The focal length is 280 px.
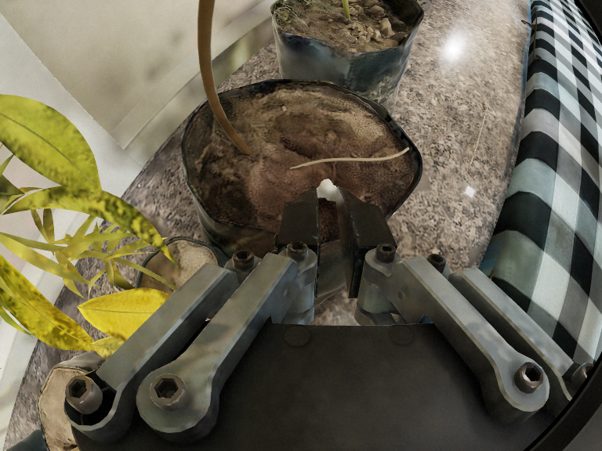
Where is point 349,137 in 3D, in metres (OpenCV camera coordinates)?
(0.029, -0.052, 0.160)

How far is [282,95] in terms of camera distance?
17.2 centimetres

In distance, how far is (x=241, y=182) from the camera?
15.5 centimetres

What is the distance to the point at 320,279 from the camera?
176 millimetres

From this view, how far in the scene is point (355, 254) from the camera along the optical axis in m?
0.078

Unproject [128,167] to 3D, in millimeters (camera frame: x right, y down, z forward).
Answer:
(-177, -59, 248)

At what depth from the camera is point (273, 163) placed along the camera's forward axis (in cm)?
15.8

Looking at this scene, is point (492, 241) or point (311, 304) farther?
point (492, 241)

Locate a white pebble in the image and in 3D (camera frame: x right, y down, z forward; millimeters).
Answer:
(329,189), at (13, -16, 129)

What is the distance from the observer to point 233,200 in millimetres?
151

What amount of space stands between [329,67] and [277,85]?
5.6cm

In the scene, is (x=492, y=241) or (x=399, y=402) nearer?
(x=399, y=402)

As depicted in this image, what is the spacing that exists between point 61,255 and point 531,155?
1.301ft

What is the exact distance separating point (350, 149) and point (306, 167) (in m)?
0.029

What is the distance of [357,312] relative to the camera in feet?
0.256

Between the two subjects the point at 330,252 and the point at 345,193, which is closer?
the point at 345,193

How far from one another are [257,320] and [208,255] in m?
0.133

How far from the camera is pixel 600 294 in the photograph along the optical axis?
0.612 ft
